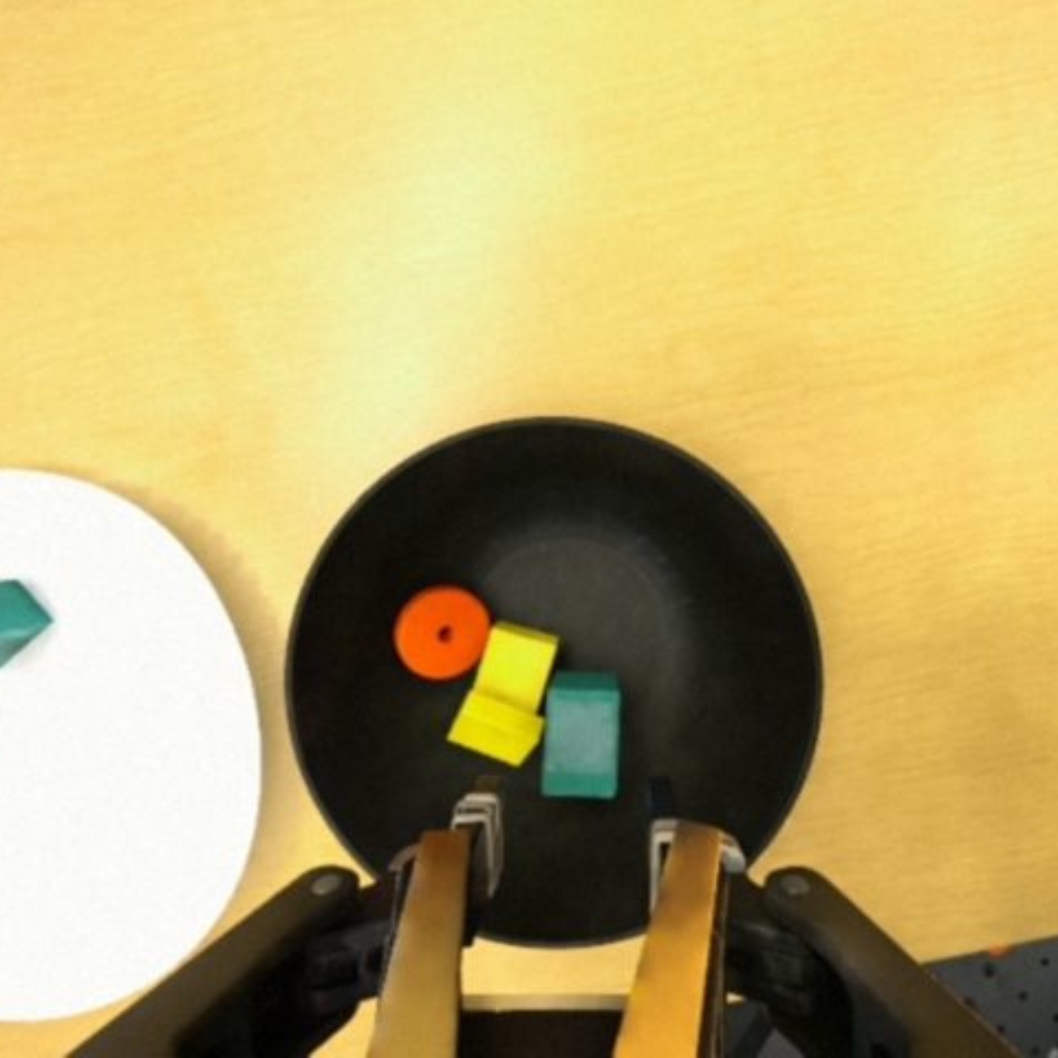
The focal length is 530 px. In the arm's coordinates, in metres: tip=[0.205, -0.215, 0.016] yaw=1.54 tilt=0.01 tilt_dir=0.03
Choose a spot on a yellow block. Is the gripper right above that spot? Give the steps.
Yellow block: pixel (521, 657)
Spot straight below the gripper: (579, 759)
Error right in the image ~ -0.024 m
Error up in the image ~ 0.029 m
Image right, in the arm's axes = (cos(yaw), sin(yaw)) = (cos(1.54), sin(1.54)) = (0.031, 1.000)
Image up, in the arm's axes = (-sin(yaw), cos(yaw)) = (-1.000, 0.031)
Move = error right * image right + error up * image up = -0.024 * (0.031, 1.000) + 0.029 * (-1.000, 0.031) = (-0.030, -0.023) m
New position = tip + move = (0.205, -0.215) + (-0.030, -0.023) = (0.175, -0.238) m
Distance to move = sqrt((-0.030)**2 + (-0.023)**2) = 0.038 m
Lined up (within 0.02 m)? 0.038 >= 0.02, so no
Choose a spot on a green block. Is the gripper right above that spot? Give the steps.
Green block: pixel (594, 724)
Spot straight below the gripper: (579, 759)
Error right in the image ~ 0.006 m
Error up in the image ~ 0.012 m
Image right, in the arm's axes = (cos(yaw), sin(yaw)) = (cos(1.54), sin(1.54)) = (0.031, 1.000)
Image up, in the arm's axes = (-sin(yaw), cos(yaw)) = (-1.000, 0.031)
Move = error right * image right + error up * image up = 0.006 * (0.031, 1.000) + 0.012 * (-1.000, 0.031) = (-0.012, 0.006) m
New position = tip + move = (0.205, -0.215) + (-0.012, 0.006) = (0.193, -0.209) m
Distance to move = sqrt((-0.012)**2 + 0.006**2) = 0.013 m
Lined up (within 0.02 m)? 0.013 < 0.02, so yes
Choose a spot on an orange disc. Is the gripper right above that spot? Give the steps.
Orange disc: pixel (468, 644)
Spot straight below the gripper: (579, 759)
Error right in the image ~ -0.046 m
Error up in the image ~ 0.034 m
Image right, in the arm's axes = (cos(yaw), sin(yaw)) = (cos(1.54), sin(1.54)) = (0.031, 1.000)
Image up, in the arm's axes = (-sin(yaw), cos(yaw)) = (-1.000, 0.031)
Move = error right * image right + error up * image up = -0.046 * (0.031, 1.000) + 0.034 * (-1.000, 0.031) = (-0.035, -0.045) m
New position = tip + move = (0.205, -0.215) + (-0.035, -0.045) = (0.170, -0.260) m
Distance to move = sqrt((-0.035)**2 + (-0.045)**2) = 0.057 m
Lined up (within 0.02 m)? 0.057 >= 0.02, so no
